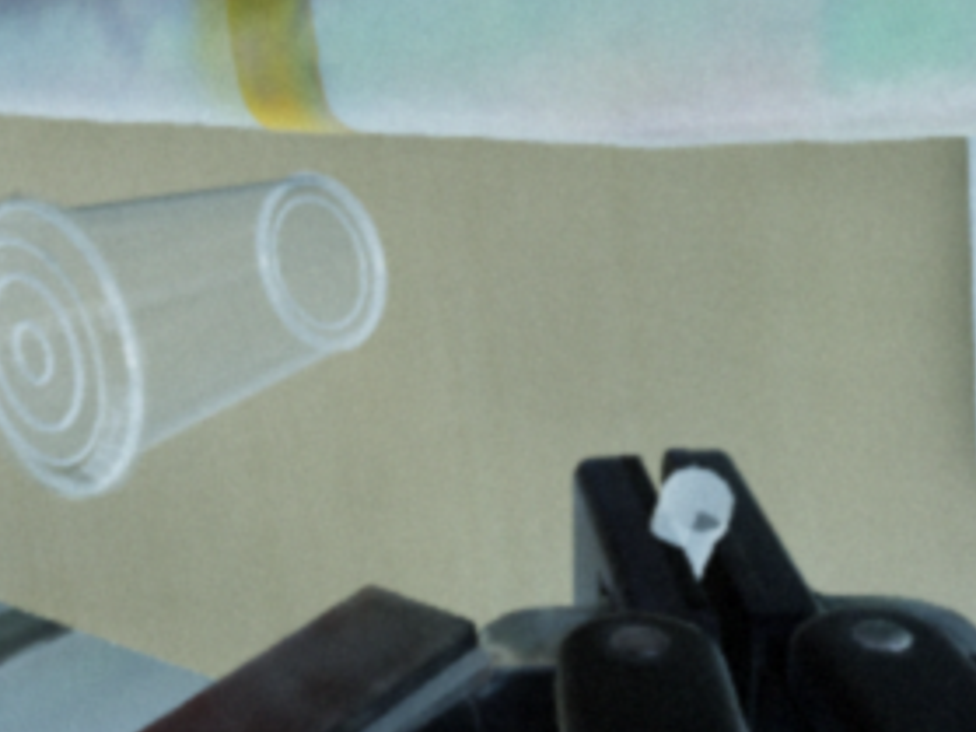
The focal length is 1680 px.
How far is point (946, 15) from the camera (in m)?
0.308
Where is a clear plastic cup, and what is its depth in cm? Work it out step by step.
Position in the image: (246, 267)
Endpoints: (212, 185), (276, 382)
Size in the image = √((276 − 212)² + (382 − 185)²) = 207 px
Actual size ≈ 6.7 cm
Depth = focal length × actual size / size in the image = 1680 × 6.7 / 207 = 54.4 cm
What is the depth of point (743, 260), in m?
0.459
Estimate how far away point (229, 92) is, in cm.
50.0
